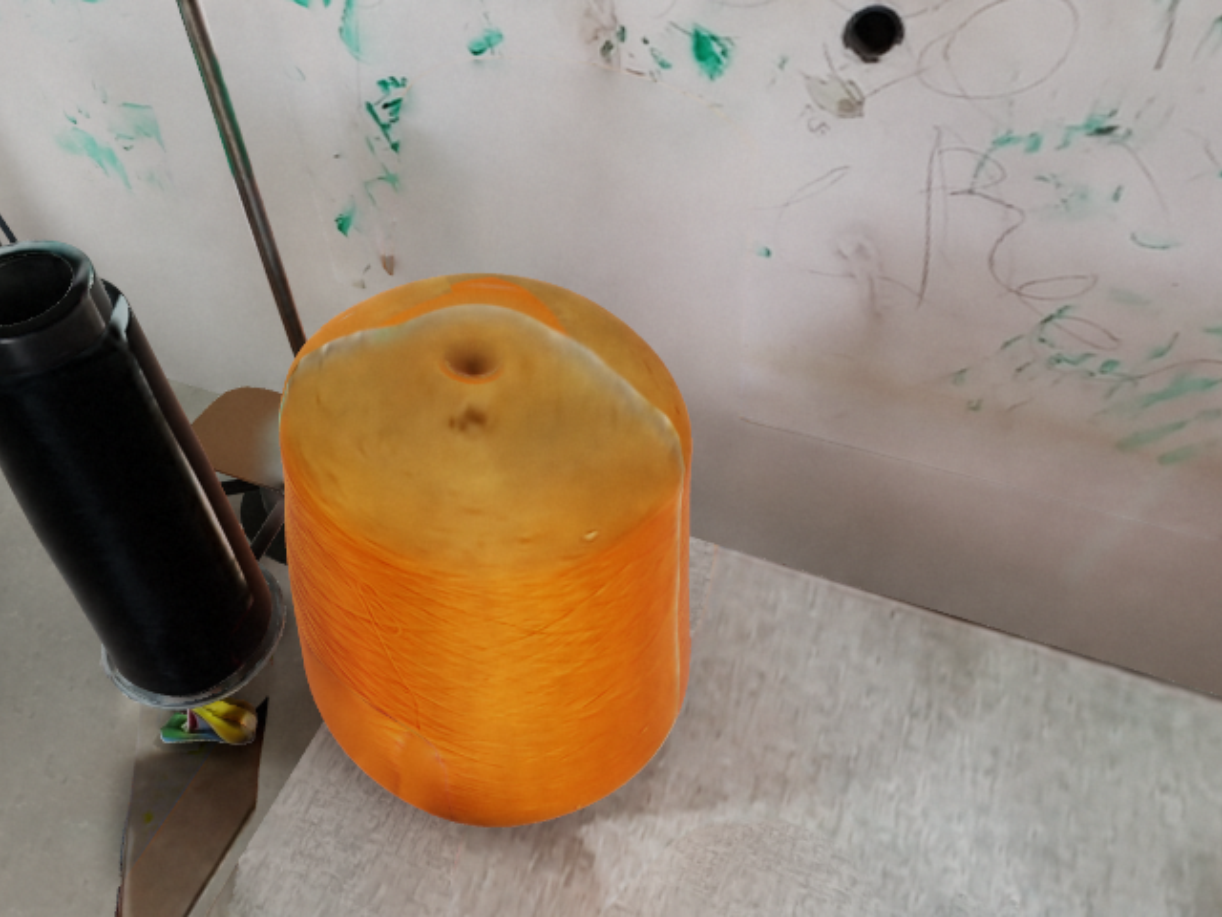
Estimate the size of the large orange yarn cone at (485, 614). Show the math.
Actual span ≈ 19.6 cm
Endpoints: (485, 273), (485, 827)
Span in pixels = 827 - 273 = 554 px
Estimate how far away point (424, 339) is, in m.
0.290
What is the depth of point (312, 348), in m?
0.303
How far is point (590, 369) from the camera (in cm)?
28.2
